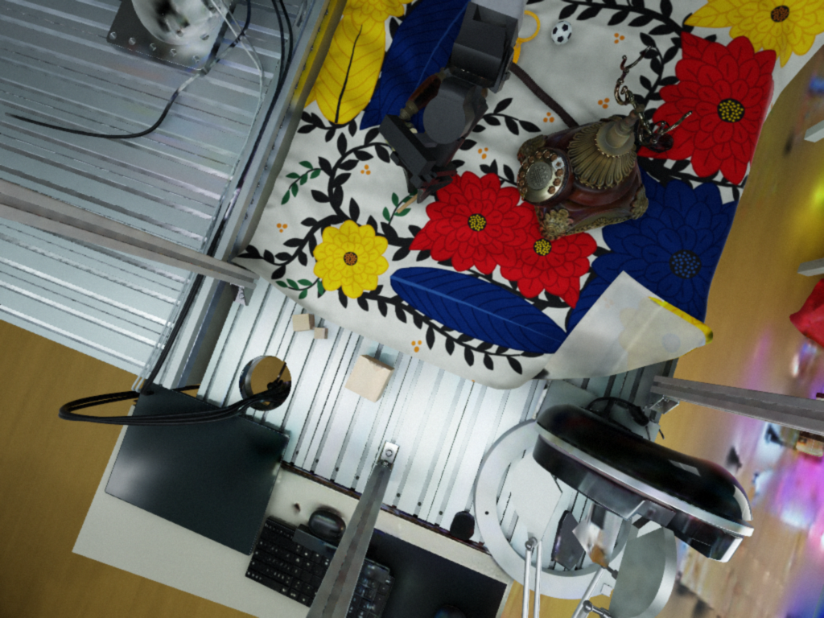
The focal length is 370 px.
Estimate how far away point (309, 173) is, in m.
0.72
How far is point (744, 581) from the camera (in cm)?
125.3
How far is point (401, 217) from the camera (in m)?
0.69
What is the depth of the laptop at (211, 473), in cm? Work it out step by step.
Real size: about 29.7 cm
Endpoints: (122, 440), (271, 495)
Apparent size = sqrt((271 - 122)^2 + (495 - 440)^2) = 159 px
Distance from the camera = focal length * real size / apparent size = 370 * 29.7 / 159 = 69.1 cm
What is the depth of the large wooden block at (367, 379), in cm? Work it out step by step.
Real size: about 6.9 cm
Endpoints: (360, 395), (378, 360)
Apparent size = sqrt((378 - 360)^2 + (395 - 360)^2) = 39 px
Distance from the camera = focal length * real size / apparent size = 370 * 6.9 / 39 = 65.5 cm
